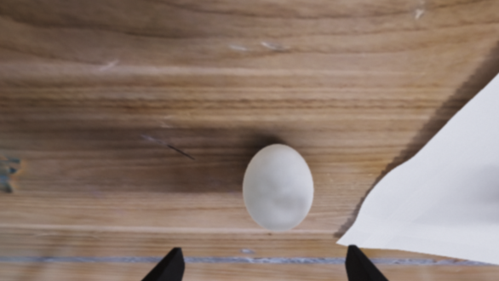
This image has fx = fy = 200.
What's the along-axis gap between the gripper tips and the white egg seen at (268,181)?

~0.024 meters

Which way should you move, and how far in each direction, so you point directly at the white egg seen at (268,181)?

right 0.002 meters / up 0.022 meters

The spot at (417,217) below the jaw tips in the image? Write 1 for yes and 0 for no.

0

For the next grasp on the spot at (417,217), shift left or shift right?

right

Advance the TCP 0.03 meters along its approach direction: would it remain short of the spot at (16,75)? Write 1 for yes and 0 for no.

1

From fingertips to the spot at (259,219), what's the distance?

~0.023 meters

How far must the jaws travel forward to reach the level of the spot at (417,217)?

~0.078 meters

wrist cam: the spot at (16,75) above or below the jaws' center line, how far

up 0.074 meters

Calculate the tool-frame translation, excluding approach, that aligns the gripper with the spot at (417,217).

right 0.140 meters / down 0.064 meters

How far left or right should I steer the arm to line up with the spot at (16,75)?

left 0.134 meters

